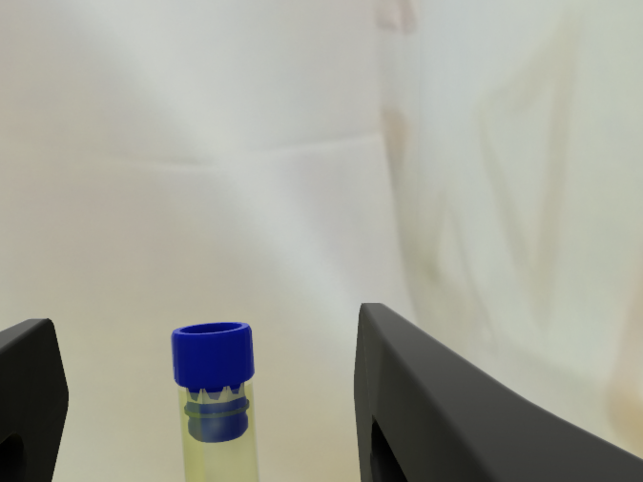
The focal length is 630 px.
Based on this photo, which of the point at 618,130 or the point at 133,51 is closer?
the point at 618,130

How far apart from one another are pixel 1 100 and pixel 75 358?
135 millimetres

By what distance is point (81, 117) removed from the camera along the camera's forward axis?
32.1 centimetres

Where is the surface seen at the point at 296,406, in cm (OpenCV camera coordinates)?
(-1.5, 9.4, 35.5)

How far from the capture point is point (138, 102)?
33.4 cm

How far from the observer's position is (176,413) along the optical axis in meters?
0.334

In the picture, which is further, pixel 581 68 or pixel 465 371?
pixel 581 68

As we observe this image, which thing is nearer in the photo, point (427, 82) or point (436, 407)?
point (436, 407)

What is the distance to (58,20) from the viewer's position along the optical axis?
0.318 metres

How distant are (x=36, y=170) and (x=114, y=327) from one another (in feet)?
0.292

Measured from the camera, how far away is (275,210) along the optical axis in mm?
359

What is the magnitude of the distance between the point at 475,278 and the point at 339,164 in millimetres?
107

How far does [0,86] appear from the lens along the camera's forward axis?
1.001 feet

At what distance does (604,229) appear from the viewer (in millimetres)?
191

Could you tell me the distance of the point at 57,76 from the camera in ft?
1.039

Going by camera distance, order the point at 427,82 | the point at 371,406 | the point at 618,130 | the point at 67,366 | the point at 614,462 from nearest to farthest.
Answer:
the point at 614,462
the point at 371,406
the point at 618,130
the point at 67,366
the point at 427,82

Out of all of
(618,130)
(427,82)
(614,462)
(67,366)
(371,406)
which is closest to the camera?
(614,462)

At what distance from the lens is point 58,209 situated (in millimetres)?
315

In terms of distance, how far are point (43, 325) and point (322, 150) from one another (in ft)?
1.002

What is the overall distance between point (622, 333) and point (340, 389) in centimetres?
19.8

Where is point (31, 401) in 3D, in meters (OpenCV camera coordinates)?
(-0.034, 0.019, 0.070)

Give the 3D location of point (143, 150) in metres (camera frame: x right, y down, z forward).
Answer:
(-0.095, -0.049, 0.333)

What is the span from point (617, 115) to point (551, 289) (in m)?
0.076
